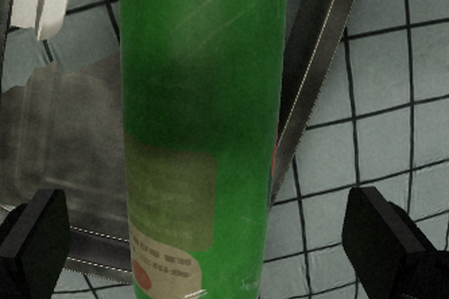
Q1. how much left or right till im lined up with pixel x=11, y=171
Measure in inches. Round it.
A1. Close to 4 inches to the left.

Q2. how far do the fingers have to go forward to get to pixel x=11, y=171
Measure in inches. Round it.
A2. 4 inches in the pointing direction.

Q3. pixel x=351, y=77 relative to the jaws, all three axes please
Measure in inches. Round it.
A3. 3 inches to the right, 1 inch up and 4 inches forward from the fingertips.

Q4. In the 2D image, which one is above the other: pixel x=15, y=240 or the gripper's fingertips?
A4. The gripper's fingertips appear above pixel x=15, y=240 in the 2D image.

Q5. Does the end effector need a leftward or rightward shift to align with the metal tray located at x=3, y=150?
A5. Left!

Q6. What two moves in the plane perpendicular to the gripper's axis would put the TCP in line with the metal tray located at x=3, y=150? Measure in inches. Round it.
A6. To center the metal tray located at x=3, y=150 on the tool axis, the gripper moves 5 inches to the left and 1 inch down.

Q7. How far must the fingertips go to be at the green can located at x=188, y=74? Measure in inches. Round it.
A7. The green can located at x=188, y=74 is 2 inches away.

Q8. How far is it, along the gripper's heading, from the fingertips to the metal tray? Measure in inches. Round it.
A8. 4 inches more.

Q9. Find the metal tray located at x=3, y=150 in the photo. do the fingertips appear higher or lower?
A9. The fingertips are lower in the photo.

